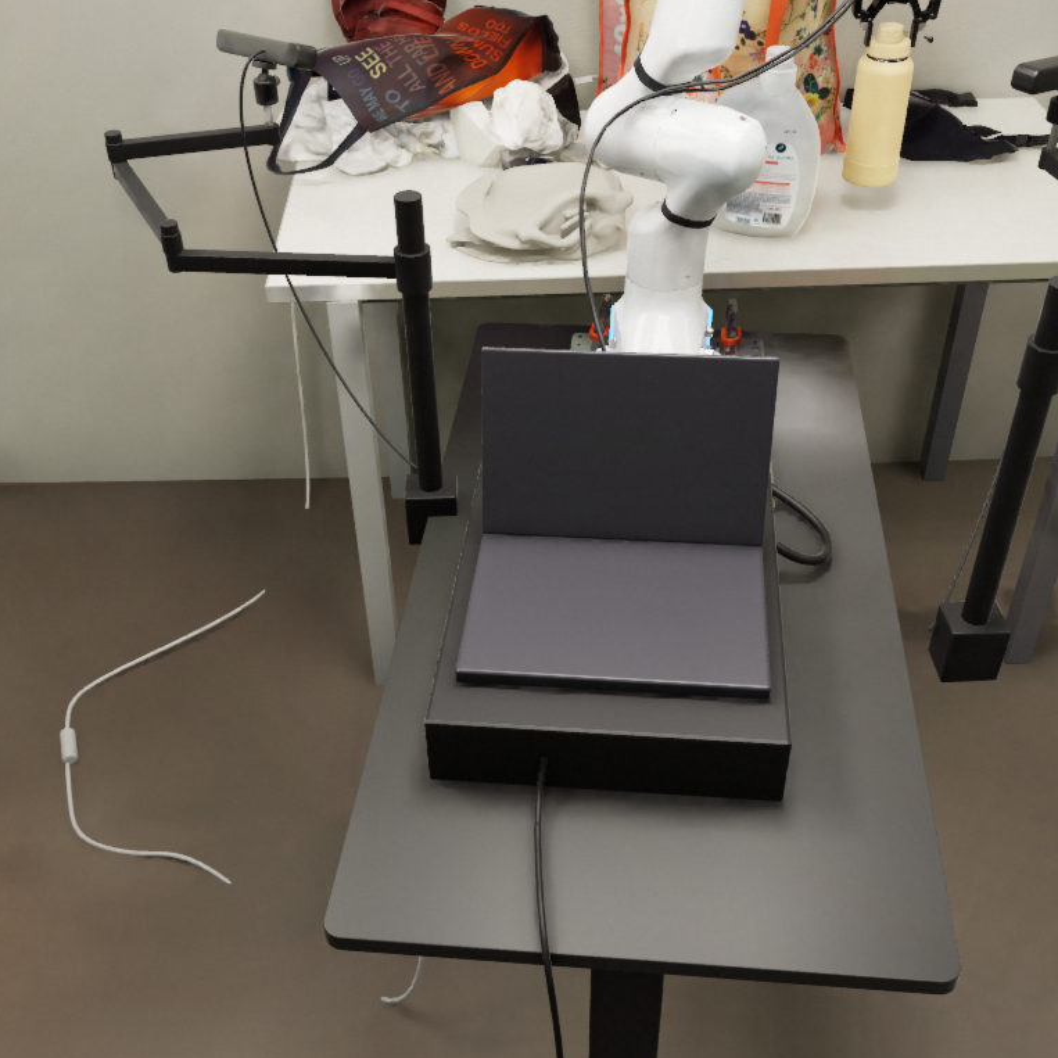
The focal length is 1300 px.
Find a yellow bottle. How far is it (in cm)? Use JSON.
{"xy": [868, 126], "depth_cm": 219.6}
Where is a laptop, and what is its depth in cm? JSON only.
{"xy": [592, 479], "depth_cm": 150.1}
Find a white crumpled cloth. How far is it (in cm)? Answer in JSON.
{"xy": [538, 122], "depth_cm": 238.5}
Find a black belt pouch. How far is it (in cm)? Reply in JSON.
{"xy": [926, 121], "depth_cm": 247.2}
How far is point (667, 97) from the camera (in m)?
1.697
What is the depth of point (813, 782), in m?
1.381
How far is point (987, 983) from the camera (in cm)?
216.9
